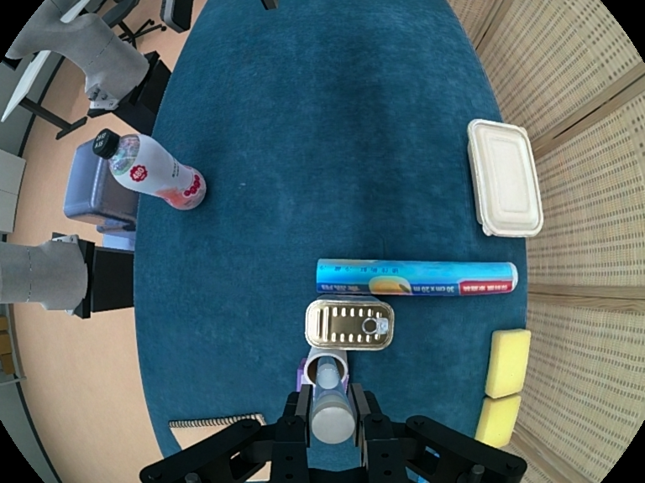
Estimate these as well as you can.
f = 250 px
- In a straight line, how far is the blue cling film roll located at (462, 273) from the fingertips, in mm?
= 259
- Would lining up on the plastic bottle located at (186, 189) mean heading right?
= no
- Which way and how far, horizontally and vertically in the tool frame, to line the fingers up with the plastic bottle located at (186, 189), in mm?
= 199 left, 183 up
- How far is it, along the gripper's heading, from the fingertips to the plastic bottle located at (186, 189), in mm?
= 182
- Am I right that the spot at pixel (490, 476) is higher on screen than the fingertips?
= no
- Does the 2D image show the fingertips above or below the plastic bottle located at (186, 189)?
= below
